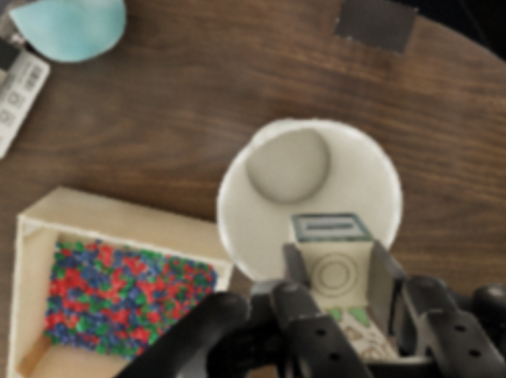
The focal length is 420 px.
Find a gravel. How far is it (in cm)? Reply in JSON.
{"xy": [58, 288], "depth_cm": 32.6}
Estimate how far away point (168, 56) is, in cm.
27.8
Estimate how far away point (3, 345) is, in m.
0.357
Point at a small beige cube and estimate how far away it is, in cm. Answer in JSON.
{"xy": [329, 236], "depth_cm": 15.9}
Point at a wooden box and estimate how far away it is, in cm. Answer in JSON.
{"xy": [48, 374], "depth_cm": 30.9}
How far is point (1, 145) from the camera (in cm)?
28.4
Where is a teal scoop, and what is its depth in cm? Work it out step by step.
Pixel: (79, 13)
Endpoints: (29, 41), (123, 7)
Span in pixels = √((123 − 29)² + (41 − 7)²) = 100 px
True span ≈ 5.4 cm
Depth = focal length × true span ÷ span in pixels = 420 × 5.4 ÷ 100 = 22.7 cm
